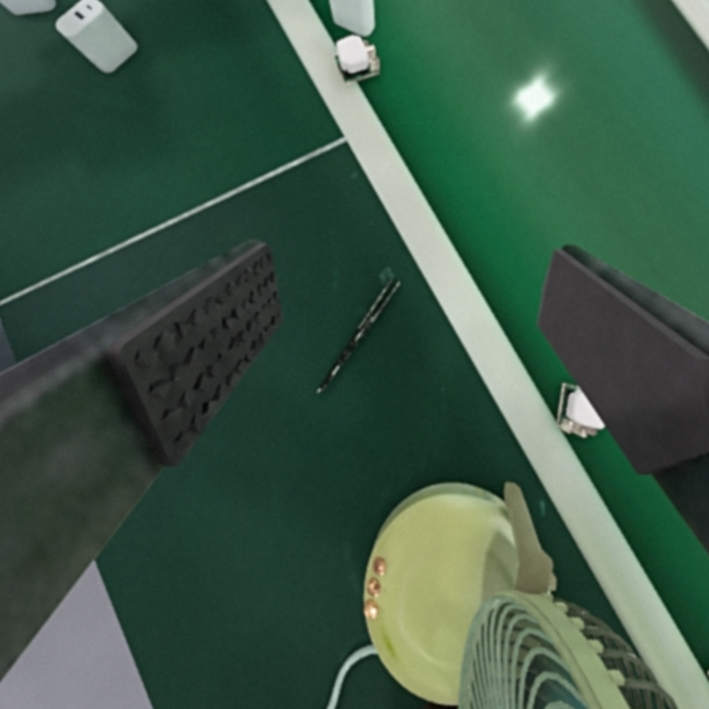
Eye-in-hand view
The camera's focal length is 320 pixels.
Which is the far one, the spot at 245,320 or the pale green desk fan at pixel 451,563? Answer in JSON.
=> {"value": "pale green desk fan at pixel 451,563"}
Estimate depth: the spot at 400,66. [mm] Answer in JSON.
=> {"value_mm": 291}
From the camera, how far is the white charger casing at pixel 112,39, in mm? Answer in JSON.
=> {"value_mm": 315}
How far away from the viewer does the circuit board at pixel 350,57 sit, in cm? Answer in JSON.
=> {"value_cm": 27.6}
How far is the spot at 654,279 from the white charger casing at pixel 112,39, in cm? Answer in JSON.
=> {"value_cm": 61.4}
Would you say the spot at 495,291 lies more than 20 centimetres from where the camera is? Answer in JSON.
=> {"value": true}
